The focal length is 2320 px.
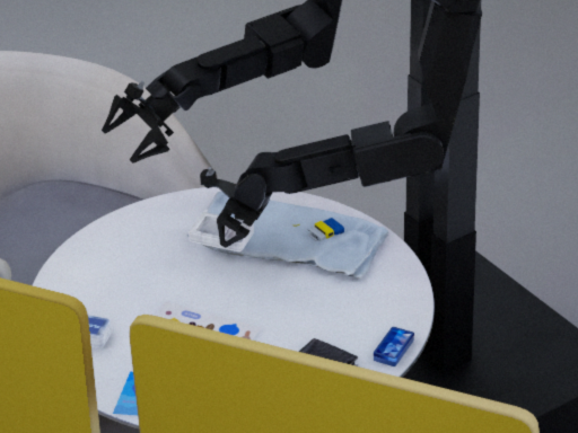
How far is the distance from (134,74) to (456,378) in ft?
6.097

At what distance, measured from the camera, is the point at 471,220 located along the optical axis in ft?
15.916

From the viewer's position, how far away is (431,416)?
2.850 meters

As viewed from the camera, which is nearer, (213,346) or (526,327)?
(213,346)

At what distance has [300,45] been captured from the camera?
15.448 feet

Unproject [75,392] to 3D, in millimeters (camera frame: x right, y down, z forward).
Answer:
(-285, 235, 3088)

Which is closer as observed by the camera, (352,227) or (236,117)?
(352,227)

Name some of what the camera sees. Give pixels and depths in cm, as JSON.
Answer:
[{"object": "blue rectangular case", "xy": [387, 350], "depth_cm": 439.0}]

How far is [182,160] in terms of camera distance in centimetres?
511.3

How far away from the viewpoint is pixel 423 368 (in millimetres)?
5060

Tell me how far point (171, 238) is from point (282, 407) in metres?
1.809

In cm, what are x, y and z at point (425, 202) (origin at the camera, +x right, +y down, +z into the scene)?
(28.6, -3.0, 488.3)

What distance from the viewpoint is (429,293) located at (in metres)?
4.562

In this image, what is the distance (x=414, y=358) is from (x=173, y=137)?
0.985 m

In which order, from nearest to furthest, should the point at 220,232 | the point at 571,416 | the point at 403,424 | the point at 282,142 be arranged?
1. the point at 403,424
2. the point at 220,232
3. the point at 571,416
4. the point at 282,142

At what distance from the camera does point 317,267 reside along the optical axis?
4637 mm

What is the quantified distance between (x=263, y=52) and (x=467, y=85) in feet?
1.365

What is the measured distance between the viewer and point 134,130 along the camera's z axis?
16.982 feet
